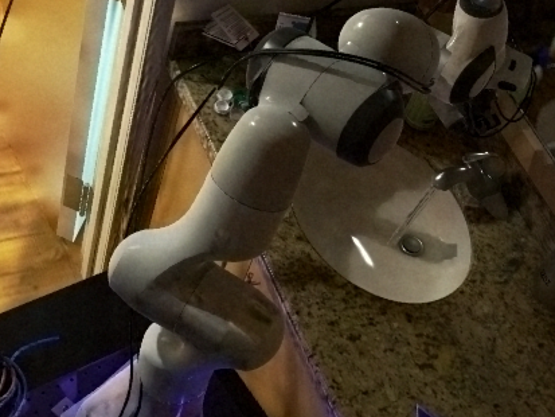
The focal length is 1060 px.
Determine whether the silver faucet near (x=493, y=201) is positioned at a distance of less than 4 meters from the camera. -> yes
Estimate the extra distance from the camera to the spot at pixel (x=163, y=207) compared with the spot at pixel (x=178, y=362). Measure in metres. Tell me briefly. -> Just about 0.92 meters.
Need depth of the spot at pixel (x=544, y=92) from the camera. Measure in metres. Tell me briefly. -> 1.96 meters, roughly.
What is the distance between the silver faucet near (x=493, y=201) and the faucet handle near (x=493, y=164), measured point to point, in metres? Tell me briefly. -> Looks like 0.08 meters.
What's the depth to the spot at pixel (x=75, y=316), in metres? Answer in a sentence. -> It's about 1.82 meters away.
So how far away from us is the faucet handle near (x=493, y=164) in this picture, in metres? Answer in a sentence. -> It's about 2.00 meters away.
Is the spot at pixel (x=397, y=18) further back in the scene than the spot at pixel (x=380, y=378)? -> no
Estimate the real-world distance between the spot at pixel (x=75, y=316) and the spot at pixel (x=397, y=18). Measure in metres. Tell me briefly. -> About 0.81 meters.
